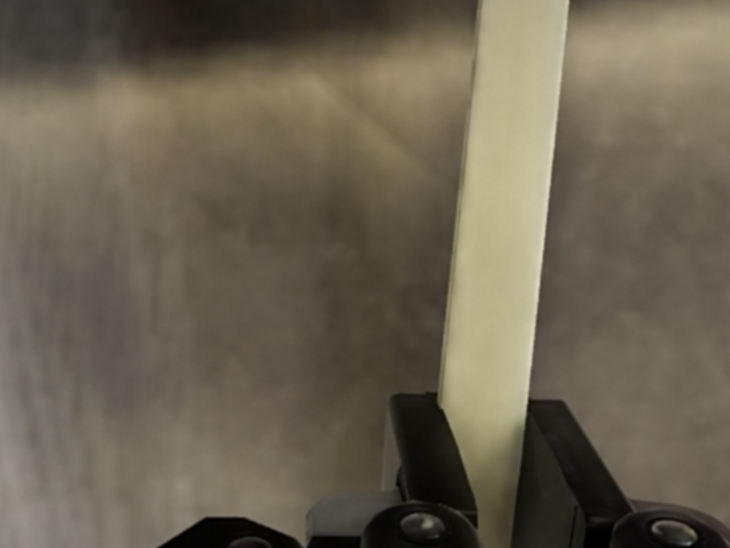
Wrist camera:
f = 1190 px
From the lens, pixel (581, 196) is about 20 cm away.
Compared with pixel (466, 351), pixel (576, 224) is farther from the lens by 5 cm.
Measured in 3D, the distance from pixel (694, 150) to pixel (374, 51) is 5 cm.
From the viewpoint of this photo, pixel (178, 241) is 20 cm away.
